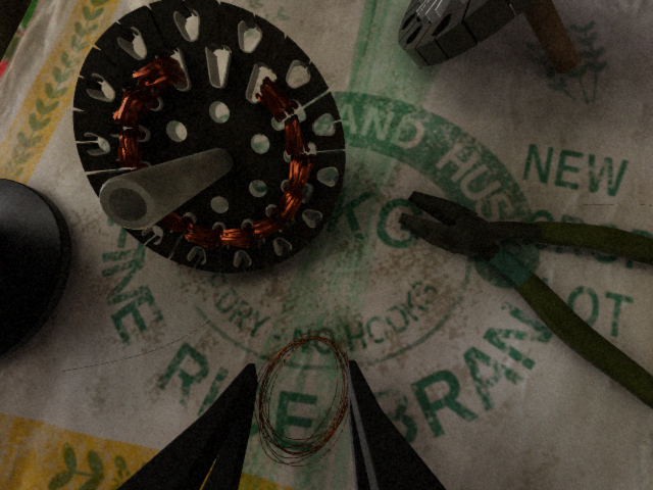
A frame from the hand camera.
The arm's lateral step to align the jaws with the green handled pliers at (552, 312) is 5 inches to the right.
From the viewpoint of this photo, the green handled pliers are 6 inches away.
Depth aside, aligning with the grey stator at (424, 26) needs a move of 3 inches to the right and 6 inches up.
